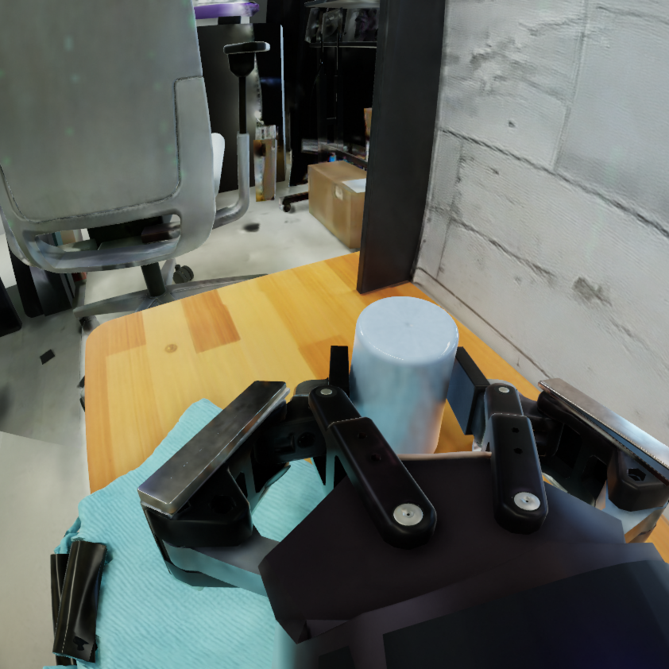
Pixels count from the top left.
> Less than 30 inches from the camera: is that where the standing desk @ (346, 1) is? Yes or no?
no
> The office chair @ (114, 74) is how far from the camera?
approximately 17.4 inches
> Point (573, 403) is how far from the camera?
approximately 4.2 inches
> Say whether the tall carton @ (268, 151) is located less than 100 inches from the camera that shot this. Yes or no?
yes
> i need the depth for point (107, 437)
approximately 7.3 inches
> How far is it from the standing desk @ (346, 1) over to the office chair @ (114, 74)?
approximately 42.5 inches
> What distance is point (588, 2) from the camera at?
approximately 4.1 inches
